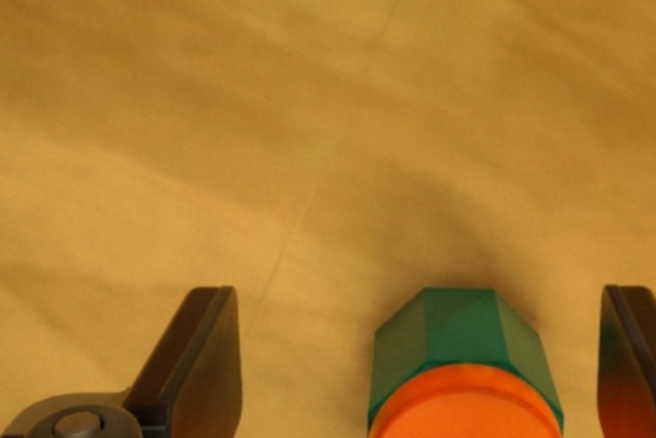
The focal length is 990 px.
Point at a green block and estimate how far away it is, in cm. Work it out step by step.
Position in the image: (458, 328)
Endpoints: (372, 362), (547, 362)
Apparent size = 547 − 372 = 175 px
Actual size ≈ 3.6 cm
Depth = focal length × actual size / apparent size = 990 × 3.6 / 175 = 20.4 cm
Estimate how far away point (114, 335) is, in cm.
22.1
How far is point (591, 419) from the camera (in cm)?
22.8
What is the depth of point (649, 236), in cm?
21.9
